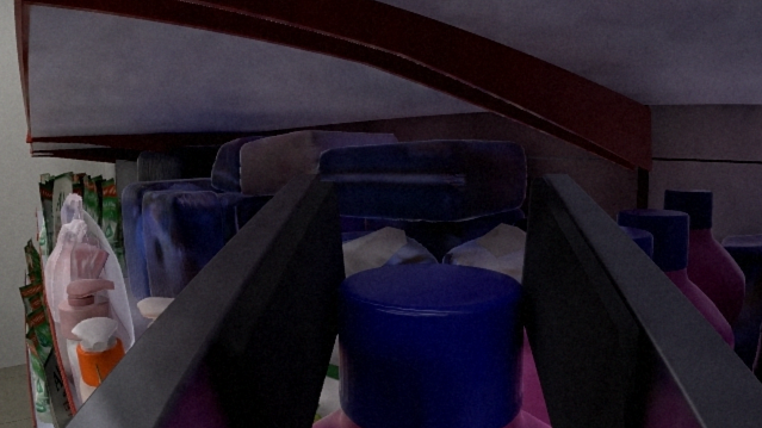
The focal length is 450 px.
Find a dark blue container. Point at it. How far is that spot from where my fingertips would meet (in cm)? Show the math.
Where the fingertips would meet: pixel (431, 242), depth ~ 7.5 cm
Dark blue container: pixel (464, 168), depth ~ 41.4 cm
Forward = object depth - fingertip depth = 41.4 - 7.5 = 33.9 cm
Right of the fingertips ~ 3.1 cm
Down from the fingertips ~ -2.8 cm
Straight-line distance = sqrt(forward**2 + right**2 + down**2) = sqrt(33.9**2 + 3.1**2 + (-2.8)**2) = 34.2 cm
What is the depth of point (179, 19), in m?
0.105
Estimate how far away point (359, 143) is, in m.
0.541
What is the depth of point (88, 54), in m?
0.169
